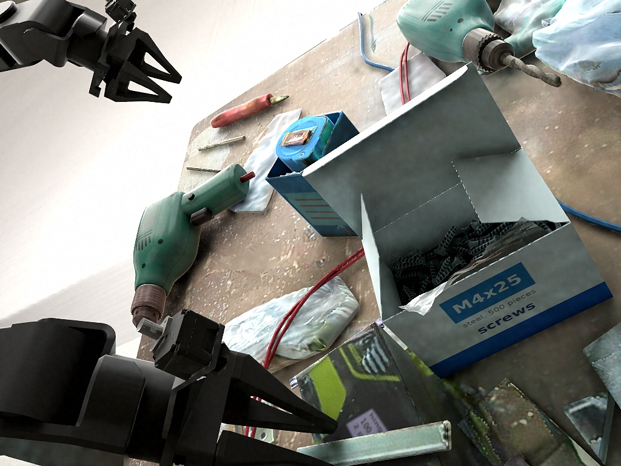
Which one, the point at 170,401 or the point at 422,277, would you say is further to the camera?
the point at 422,277

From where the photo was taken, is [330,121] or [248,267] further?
[248,267]

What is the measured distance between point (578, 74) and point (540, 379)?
228 mm

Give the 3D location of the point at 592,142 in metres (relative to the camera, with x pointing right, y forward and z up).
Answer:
(0.222, 0.495, 0.071)

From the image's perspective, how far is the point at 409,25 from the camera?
67.3cm

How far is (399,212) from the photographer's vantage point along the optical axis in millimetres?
446

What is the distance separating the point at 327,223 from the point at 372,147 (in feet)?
0.652

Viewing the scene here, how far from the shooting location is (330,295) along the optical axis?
22.08 inches

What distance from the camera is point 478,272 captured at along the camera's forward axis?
0.379 meters

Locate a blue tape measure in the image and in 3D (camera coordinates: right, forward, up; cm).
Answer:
(293, 141), at (-1.5, 56.0, 8.1)

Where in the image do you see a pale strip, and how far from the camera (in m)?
(363,450), 0.386 m

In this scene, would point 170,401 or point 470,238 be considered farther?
point 470,238

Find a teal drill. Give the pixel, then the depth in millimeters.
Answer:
(453, 40), 616 millimeters

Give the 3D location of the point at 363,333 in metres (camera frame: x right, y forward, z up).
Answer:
(0.038, 0.447, -0.071)

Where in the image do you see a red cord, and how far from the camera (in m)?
(294,312), 0.551 m

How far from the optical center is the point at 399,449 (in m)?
0.370

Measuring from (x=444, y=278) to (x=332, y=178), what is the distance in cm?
11.0

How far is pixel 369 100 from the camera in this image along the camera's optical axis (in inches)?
28.66

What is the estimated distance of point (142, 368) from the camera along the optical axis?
0.375 metres

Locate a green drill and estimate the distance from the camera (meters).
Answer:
[177,233], 0.718 meters

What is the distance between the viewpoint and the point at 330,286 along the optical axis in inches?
22.29

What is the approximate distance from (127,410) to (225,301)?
1.022 feet
